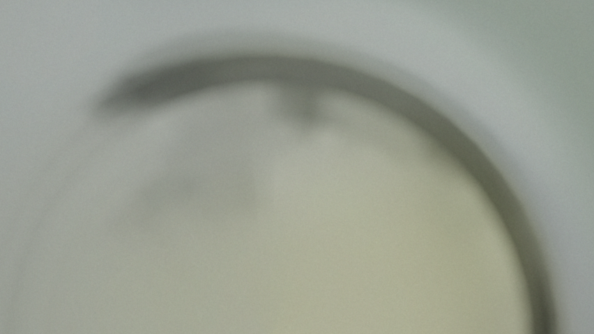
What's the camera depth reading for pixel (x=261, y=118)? Approximately 12.9 cm.
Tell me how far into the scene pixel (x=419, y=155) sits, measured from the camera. Approximately 12.7 cm.
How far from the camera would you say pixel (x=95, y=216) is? Approximately 12.8 cm.
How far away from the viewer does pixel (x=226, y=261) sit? Approximately 12.7 cm.
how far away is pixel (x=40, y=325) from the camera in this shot Approximately 12.6 cm.
